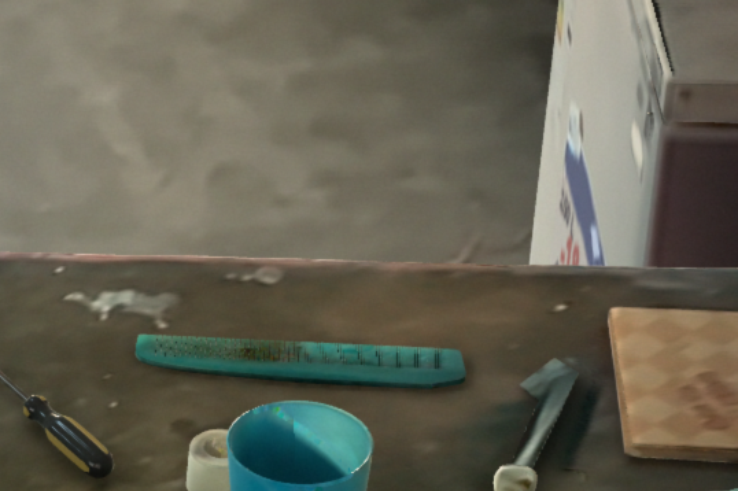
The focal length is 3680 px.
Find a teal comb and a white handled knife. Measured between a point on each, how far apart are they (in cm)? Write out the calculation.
Teal comb: at (398, 376), depth ≈ 222.8 cm
White handled knife: at (521, 475), depth ≈ 212.5 cm
Difference in the image plane ≈ 8.6 cm
Depth difference = 222.8 − 212.5 = 10.3 cm
Straight-line distance = √(difference in the image plane² + depth difference²) = √(8.6² + 10.3²) = 13.4 cm
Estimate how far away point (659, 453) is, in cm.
216.6
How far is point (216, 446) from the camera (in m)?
2.13
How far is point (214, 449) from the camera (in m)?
2.13
